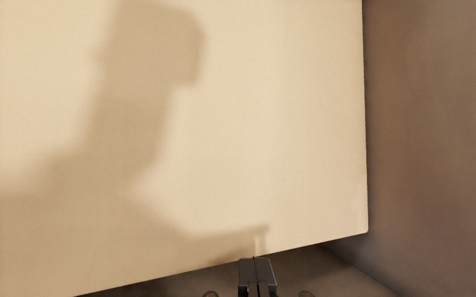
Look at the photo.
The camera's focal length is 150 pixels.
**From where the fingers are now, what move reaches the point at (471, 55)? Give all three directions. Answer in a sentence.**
In the tool frame, the point at (471, 55) is offset from the fingertips by 5.4 inches to the right, 5.0 inches up and 0.4 inches forward.

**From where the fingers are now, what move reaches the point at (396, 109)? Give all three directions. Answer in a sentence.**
In the tool frame, the point at (396, 109) is offset from the fingertips by 4.9 inches to the right, 3.9 inches up and 1.6 inches forward.

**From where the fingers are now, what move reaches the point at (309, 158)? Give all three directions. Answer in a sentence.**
In the tool frame, the point at (309, 158) is offset from the fingertips by 1.9 inches to the right, 2.3 inches up and 1.3 inches forward.

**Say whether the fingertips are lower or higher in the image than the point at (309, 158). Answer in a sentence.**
In the image, the fingertips appear lower than the point at (309, 158).

